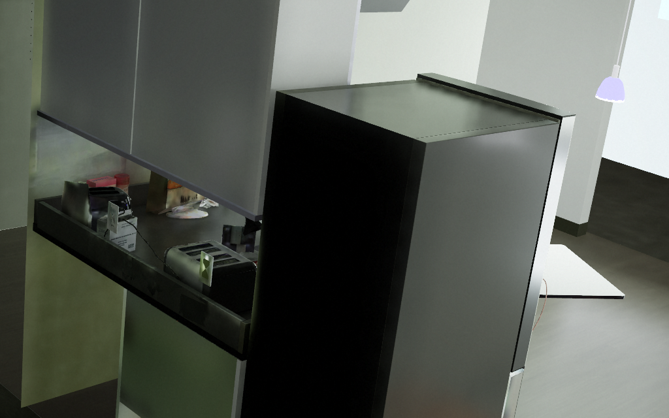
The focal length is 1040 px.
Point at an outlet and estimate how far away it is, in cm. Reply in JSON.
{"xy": [112, 226], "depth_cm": 388.9}
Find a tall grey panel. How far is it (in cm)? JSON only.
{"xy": [532, 298], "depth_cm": 344.4}
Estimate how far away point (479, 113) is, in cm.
319.9
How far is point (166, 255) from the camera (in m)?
3.731
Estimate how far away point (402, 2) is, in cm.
511.1
